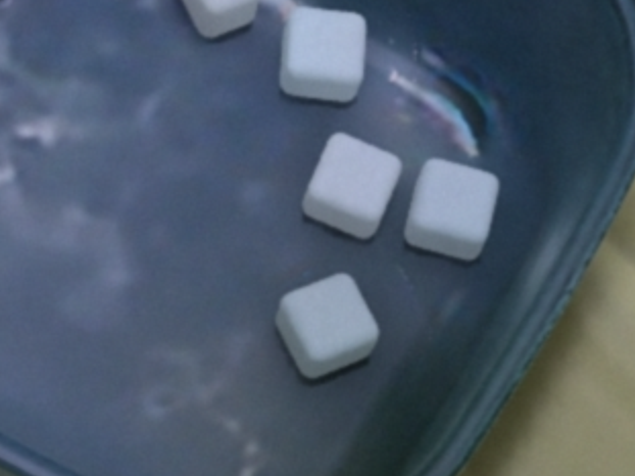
What's the depth to the white sugar cube at pixel column 348, row 168? Answer in a sentence.
Answer: The white sugar cube at pixel column 348, row 168 is at a depth of 4.0 ft.
What's the spatial distance between the white sugar cube at pixel column 348, row 168 and the surface at column 86, row 1? Answer in a sentence.
Answer: Measured point to point, the white sugar cube at pixel column 348, row 168 and the surface at column 86, row 1 are 0.2 ft apart.
what depth is the surface at column 444, row 325 at
Answer in a sentence.
Answer: The distance between the camera and the surface at column 444, row 325 comes out to 4.0 ft.
Find the distance between the surface at column 180, row 472 and the camera. Answer in a sentence.
Answer: Along the camera's viewing axis, the surface at column 180, row 472 is 4.0 ft out.
I want to know how far the surface at column 593, row 133 is from the camera. Answer in a sentence.
Answer: The camera depth at the surface at column 593, row 133 is 4.0 ft.
Estimate the real-world distance between the surface at column 552, row 336 and the surface at column 180, row 472. Answer in a sentence.
Answer: distance from the surface at column 552, row 336 to the surface at column 180, row 472 is roughly 0.3 ft
